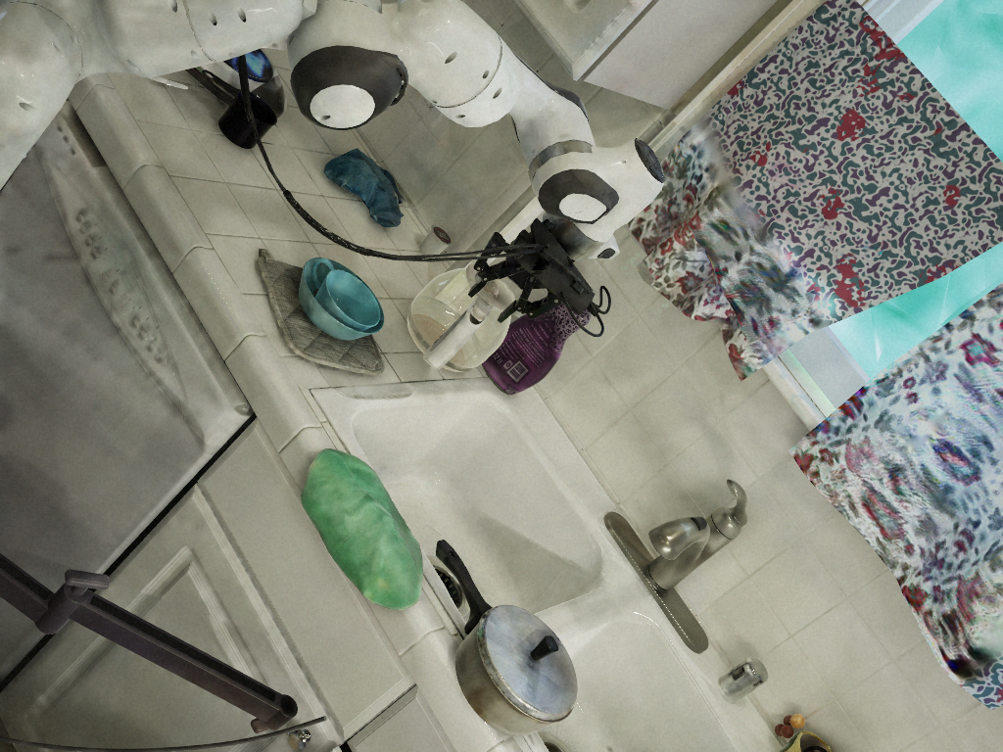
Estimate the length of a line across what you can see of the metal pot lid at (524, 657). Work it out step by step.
Actual size ~ 15.5 cm
Opposite edges: (492, 608), (564, 716)
Size in the image = sqrt((564 - 492)**2 + (716 - 608)**2) = 130 px
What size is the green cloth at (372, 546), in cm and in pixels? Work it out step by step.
Actual size ~ 22.9 cm
Opposite edges: (317, 454), (409, 606)
Size in the image = sqrt((409 - 317)**2 + (606 - 454)**2) = 178 px
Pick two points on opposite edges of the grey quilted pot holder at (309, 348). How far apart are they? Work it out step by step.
Actual size ~ 20.5 cm
Opposite edges: (260, 273), (365, 373)
Size in the image = sqrt((365 - 260)**2 + (373 - 273)**2) = 145 px
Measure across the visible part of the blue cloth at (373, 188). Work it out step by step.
Actual size ~ 15.3 cm
Opposite edges: (338, 156), (403, 216)
Size in the image = sqrt((403 - 338)**2 + (216 - 156)**2) = 88 px
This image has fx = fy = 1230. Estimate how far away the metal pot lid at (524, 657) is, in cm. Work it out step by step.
Depth = focal length * actual size / size in the image = 1230 * 15.5 / 130 = 146.7 cm
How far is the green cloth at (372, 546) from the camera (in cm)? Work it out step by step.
Depth = focal length * actual size / size in the image = 1230 * 22.9 / 178 = 158.2 cm
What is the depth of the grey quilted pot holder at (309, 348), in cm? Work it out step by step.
Depth = focal length * actual size / size in the image = 1230 * 20.5 / 145 = 173.9 cm
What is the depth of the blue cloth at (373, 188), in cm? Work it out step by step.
Depth = focal length * actual size / size in the image = 1230 * 15.3 / 88 = 213.9 cm
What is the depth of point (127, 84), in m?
1.863
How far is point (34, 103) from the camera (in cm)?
123.1
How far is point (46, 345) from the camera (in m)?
1.867
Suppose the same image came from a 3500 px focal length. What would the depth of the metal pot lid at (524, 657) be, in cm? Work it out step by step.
Depth = focal length * actual size / size in the image = 3500 * 15.5 / 130 = 417.3 cm
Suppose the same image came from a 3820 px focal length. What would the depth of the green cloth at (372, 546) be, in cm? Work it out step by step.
Depth = focal length * actual size / size in the image = 3820 * 22.9 / 178 = 491.4 cm
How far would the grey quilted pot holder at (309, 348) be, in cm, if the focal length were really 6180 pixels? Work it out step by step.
Depth = focal length * actual size / size in the image = 6180 * 20.5 / 145 = 873.7 cm
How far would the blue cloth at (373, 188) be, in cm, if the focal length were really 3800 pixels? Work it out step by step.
Depth = focal length * actual size / size in the image = 3800 * 15.3 / 88 = 660.7 cm
